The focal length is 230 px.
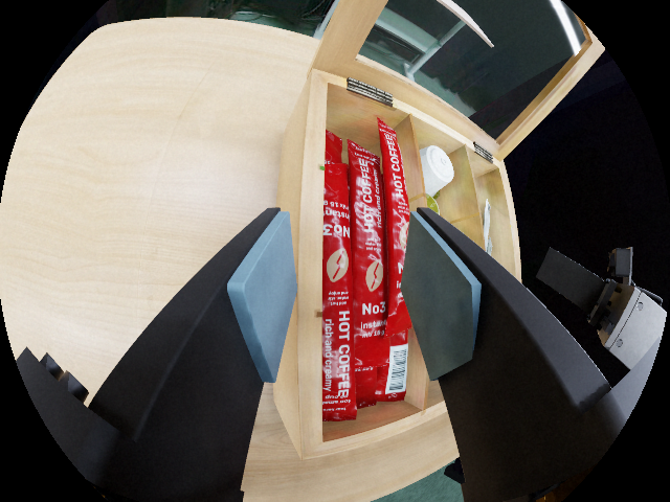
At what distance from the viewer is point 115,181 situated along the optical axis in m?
0.123

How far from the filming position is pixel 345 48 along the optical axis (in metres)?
0.110

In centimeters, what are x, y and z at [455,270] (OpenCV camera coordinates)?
(2.2, 0.4, 3.8)

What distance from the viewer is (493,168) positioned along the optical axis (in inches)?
8.26

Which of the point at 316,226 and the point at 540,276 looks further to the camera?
the point at 540,276

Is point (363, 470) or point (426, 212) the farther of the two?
point (363, 470)

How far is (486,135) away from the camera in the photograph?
0.179 metres

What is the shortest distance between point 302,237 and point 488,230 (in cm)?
21.1

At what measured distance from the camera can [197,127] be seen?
157 mm

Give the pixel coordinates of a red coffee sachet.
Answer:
[395, 381]

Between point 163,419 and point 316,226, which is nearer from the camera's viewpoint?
point 163,419

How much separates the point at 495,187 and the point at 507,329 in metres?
0.255

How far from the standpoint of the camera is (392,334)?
4.86 inches

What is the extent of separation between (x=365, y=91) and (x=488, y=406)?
17.3 cm

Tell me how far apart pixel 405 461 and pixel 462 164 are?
334mm

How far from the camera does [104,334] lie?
4.12 inches

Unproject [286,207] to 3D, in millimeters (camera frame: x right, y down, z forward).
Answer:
(-29, -26, 134)

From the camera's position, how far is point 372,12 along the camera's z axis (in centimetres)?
8.6
